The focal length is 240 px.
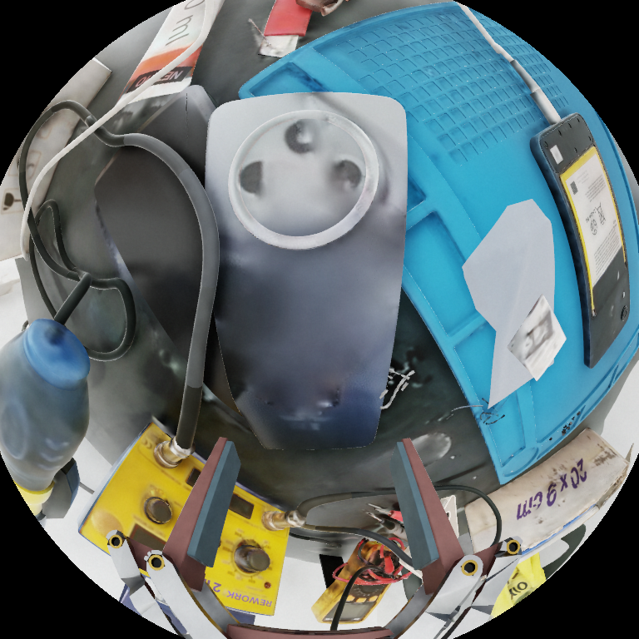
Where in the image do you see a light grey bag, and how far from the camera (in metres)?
[510,271], 0.082 metres

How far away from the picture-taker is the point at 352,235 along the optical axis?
0.082 m

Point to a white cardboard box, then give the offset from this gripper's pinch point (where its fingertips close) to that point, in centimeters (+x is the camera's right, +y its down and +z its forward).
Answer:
(532, 486), offset (22.0, 10.9, 1.7)

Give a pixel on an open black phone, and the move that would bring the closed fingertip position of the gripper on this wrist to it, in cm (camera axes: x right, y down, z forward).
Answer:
(560, 198), offset (12.5, -12.3, -4.8)

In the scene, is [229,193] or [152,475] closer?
[229,193]

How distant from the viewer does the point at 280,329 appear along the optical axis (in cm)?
9.6

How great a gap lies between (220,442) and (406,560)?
0.396ft

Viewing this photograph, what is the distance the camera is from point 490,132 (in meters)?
0.066

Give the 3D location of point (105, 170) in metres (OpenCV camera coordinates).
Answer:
(-0.111, -0.077, 0.070)

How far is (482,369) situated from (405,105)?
134 millimetres

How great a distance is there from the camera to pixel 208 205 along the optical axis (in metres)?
0.073

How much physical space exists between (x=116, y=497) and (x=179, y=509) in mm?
42

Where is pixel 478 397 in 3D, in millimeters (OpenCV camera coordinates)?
(92, 45, 111)

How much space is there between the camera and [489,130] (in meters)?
0.065

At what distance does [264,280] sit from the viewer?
0.089 metres

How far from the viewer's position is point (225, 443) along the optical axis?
0.312 ft

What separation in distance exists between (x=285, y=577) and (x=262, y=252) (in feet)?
2.099

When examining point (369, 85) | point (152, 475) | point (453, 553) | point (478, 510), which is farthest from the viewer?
point (478, 510)

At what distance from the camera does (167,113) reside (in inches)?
2.46

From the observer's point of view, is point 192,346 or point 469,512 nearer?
point 192,346
